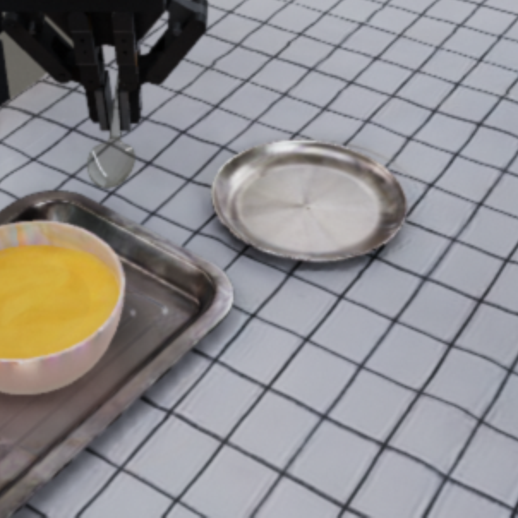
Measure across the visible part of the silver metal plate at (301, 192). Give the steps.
Actual size ≈ 13.9 cm
Edges: (210, 189), (406, 211)
Size in the image = sqrt((406 - 210)^2 + (211 - 189)^2) = 197 px
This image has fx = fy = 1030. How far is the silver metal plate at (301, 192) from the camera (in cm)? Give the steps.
Depth = focal length * actual size / size in the image = 1030 * 13.9 / 197 = 72.7 cm
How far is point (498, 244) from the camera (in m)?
0.712
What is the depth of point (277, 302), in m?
0.671
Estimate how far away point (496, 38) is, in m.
0.930
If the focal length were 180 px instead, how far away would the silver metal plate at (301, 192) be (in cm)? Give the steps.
Depth = focal length * actual size / size in the image = 180 * 13.9 / 197 = 12.7 cm
